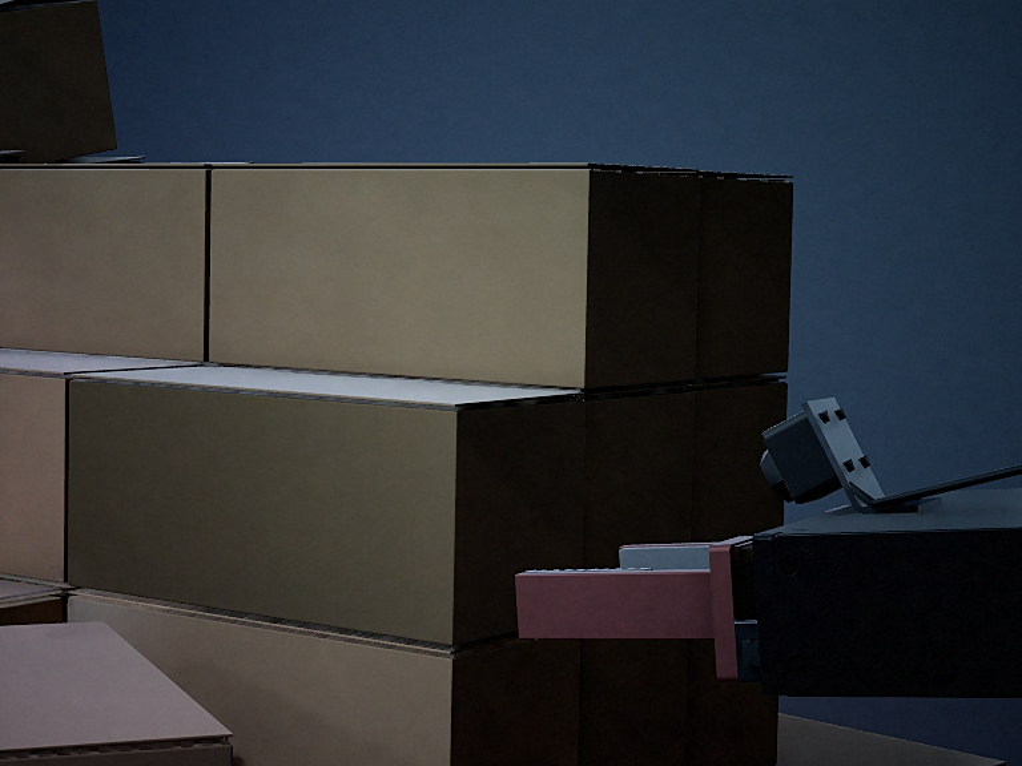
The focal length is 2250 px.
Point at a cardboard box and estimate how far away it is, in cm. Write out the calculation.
Location: (330, 274)
Endpoints: (210, 271), (697, 277)
Apparent size = √((697 − 210)² + (277 − 271)²) = 487 px
Actual size ≈ 23.3 cm
Depth = focal length × actual size / apparent size = 2250 × 23.3 / 487 = 107.6 cm
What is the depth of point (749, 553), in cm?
61.2
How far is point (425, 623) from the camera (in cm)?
88.4
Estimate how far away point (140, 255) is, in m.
1.097
